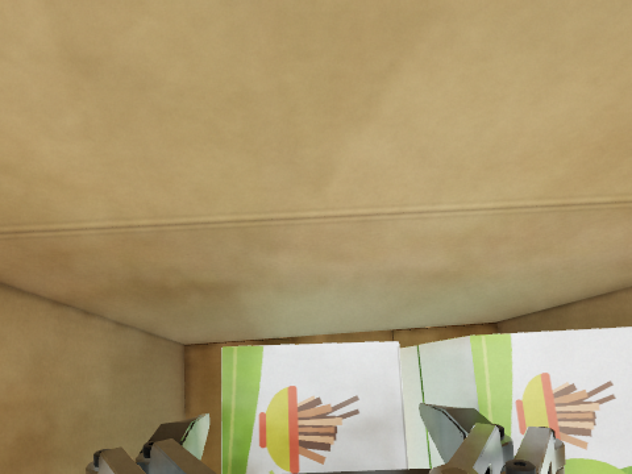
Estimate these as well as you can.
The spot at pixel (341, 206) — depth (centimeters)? 12.5 centimeters
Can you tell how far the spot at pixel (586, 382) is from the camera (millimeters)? 212 millimeters
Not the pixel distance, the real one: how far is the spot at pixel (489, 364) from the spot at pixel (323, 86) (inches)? 6.6 inches
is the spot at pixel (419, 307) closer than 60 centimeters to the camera yes
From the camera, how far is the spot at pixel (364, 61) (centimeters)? 7.2 centimeters
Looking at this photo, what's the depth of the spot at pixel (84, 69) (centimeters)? 6.9 centimeters
